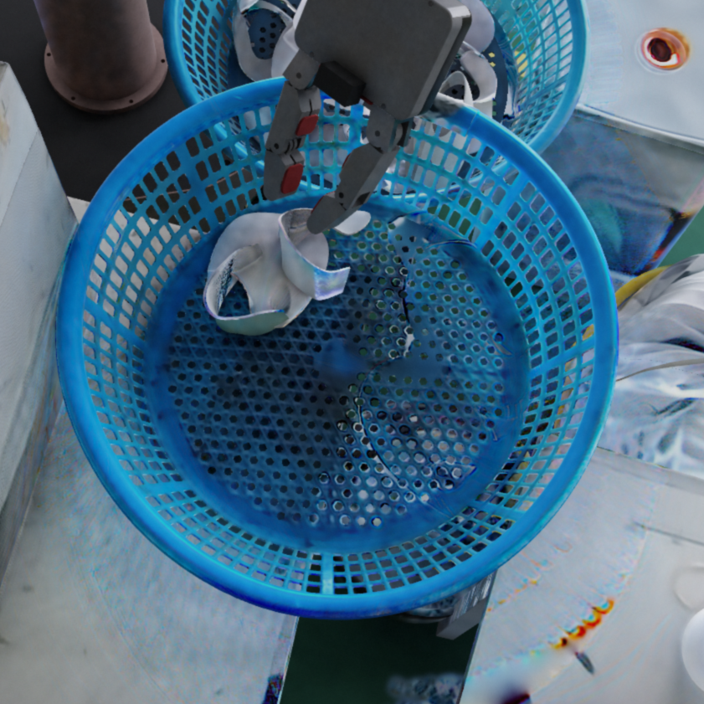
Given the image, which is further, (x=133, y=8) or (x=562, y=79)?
(x=133, y=8)

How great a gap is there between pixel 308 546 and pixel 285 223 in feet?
1.098

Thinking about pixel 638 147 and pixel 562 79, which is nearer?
pixel 562 79

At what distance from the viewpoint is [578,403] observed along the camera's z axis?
1579 millimetres

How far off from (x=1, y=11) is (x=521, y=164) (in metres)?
1.079

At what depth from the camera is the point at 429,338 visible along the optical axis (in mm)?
1202

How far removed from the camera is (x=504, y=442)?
1.166m

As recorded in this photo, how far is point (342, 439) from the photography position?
3.802 feet

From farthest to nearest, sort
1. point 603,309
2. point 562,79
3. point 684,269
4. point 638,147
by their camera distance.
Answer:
point 684,269 → point 638,147 → point 562,79 → point 603,309

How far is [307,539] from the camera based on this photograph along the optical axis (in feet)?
3.688

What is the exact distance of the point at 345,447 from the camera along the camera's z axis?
3.793ft

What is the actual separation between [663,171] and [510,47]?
0.283 metres

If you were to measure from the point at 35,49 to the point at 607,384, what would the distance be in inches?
47.04

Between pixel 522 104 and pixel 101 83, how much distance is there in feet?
2.142

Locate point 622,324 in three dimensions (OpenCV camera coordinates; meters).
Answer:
(0.393, -0.040, 1.619)

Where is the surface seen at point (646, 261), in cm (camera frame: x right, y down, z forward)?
(48.7, -15.0, 184.2)

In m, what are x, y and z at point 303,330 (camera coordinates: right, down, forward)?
(-0.051, -0.023, 1.197)

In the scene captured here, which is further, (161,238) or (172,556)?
(161,238)

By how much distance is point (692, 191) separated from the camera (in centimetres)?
163.1

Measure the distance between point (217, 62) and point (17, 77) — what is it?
0.446 m

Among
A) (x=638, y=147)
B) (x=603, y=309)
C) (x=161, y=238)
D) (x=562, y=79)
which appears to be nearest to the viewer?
(x=603, y=309)

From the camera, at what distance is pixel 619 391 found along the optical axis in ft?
5.053

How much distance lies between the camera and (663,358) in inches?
59.74
